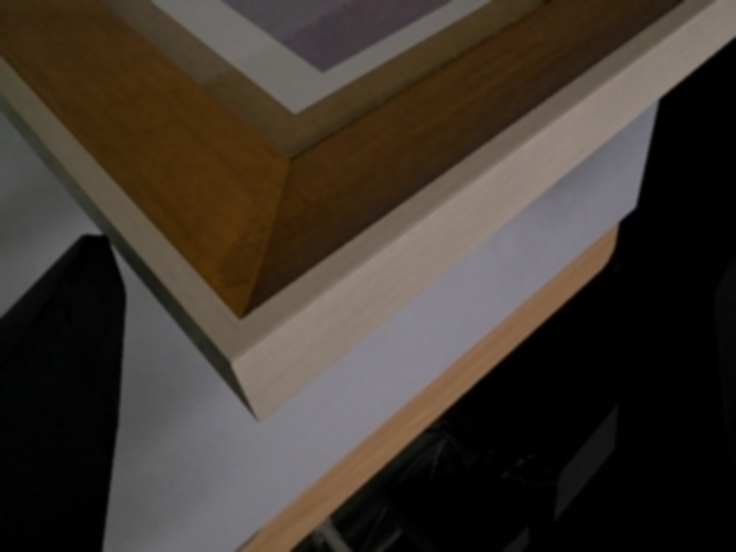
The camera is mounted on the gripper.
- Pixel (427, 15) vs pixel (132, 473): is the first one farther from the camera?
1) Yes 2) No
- 2
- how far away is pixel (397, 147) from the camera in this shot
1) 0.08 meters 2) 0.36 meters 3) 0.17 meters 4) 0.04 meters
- 1
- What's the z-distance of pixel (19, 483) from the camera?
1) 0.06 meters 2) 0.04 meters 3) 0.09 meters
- 1
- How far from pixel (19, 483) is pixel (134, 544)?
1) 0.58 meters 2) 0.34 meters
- 2
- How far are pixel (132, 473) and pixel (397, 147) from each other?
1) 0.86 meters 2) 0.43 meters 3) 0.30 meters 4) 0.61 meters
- 3
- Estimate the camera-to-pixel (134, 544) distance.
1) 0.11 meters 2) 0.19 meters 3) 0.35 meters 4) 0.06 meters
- 3
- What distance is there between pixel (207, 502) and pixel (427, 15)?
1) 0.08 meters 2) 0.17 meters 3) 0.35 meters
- 3
